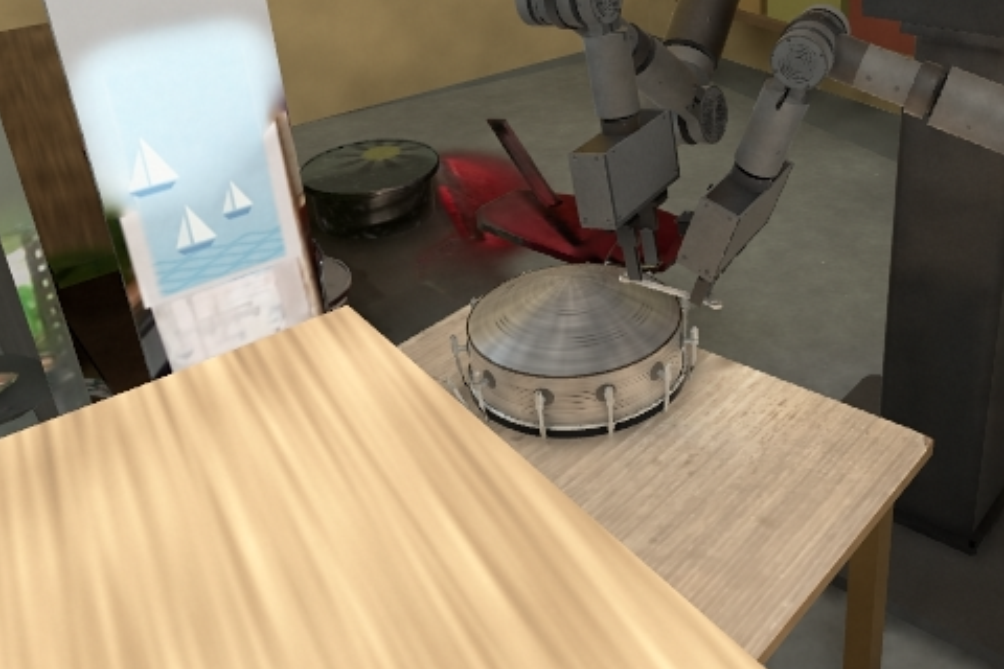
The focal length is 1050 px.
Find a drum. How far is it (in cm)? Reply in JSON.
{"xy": [605, 348], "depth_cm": 122.9}
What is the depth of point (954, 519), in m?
1.541
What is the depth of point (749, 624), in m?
0.979
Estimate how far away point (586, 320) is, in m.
1.249
